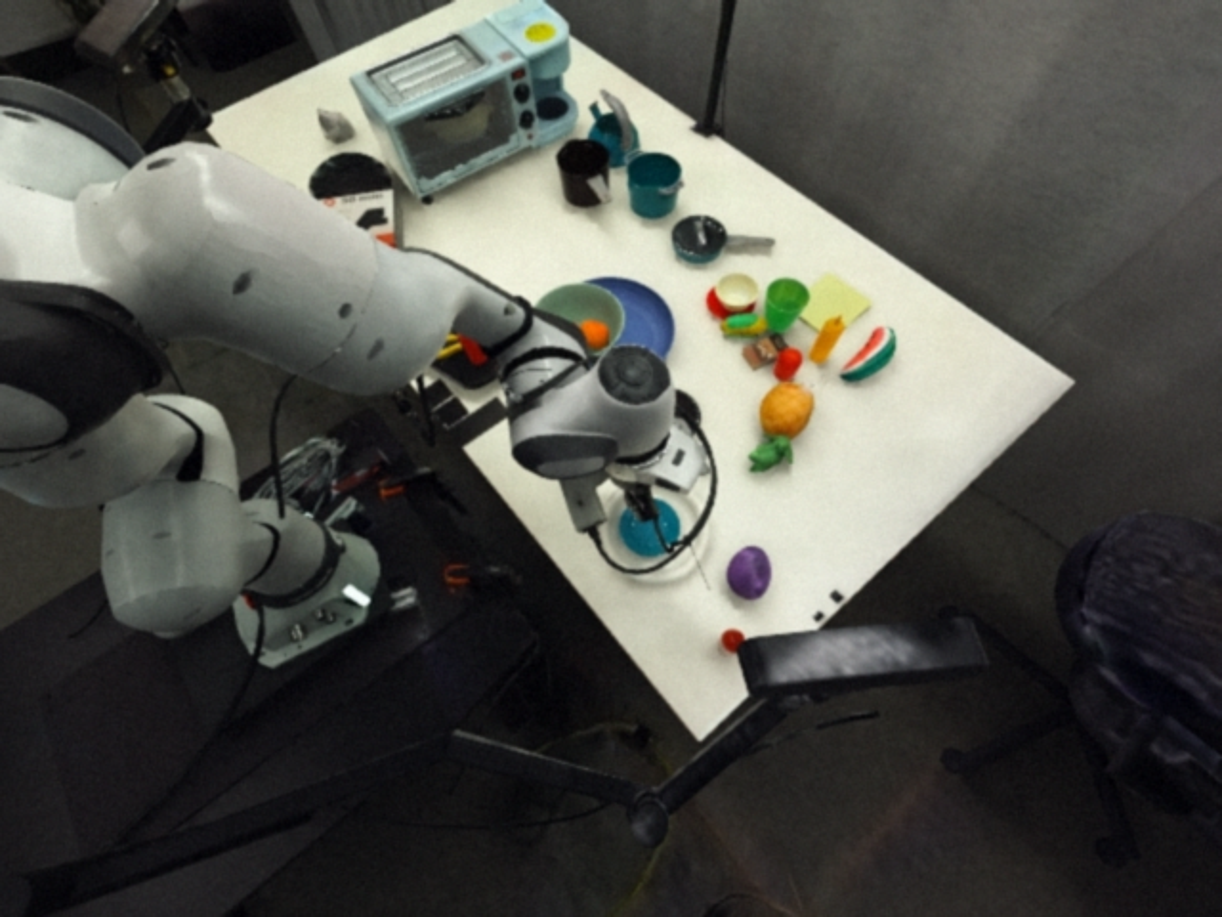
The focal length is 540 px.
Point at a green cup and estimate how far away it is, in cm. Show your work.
Position in the image: (781, 316)
Opposite edges: (786, 277), (786, 330)
Size in pixels = 330 - 277 = 53 px
Physical size: about 9.6 cm
Depth = focal length * physical size / size in pixels = 540 * 9.6 / 53 = 97.8 cm
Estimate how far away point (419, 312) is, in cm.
37.0
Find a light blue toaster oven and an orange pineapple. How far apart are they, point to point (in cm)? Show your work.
Light blue toaster oven: pixel (516, 100), depth: about 113.4 cm
Orange pineapple: pixel (779, 409), depth: about 88.0 cm
Offset across the image: about 82.7 cm
Depth offset = 113.4 - 88.0 = 25.4 cm
Total distance = sqrt(offset across the image^2 + depth offset^2) = sqrt(82.7^2 + 25.4^2) = 86.5 cm
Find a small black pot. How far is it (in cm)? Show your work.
Position in the image: (577, 157)
Opposite edges: (582, 139), (585, 208)
Size in pixels = sqrt((585 - 582)^2 + (208 - 139)^2) = 69 px
Physical size: about 14.4 cm
Depth = focal length * physical size / size in pixels = 540 * 14.4 / 69 = 112.7 cm
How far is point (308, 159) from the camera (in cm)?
129.4
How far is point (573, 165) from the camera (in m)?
1.195
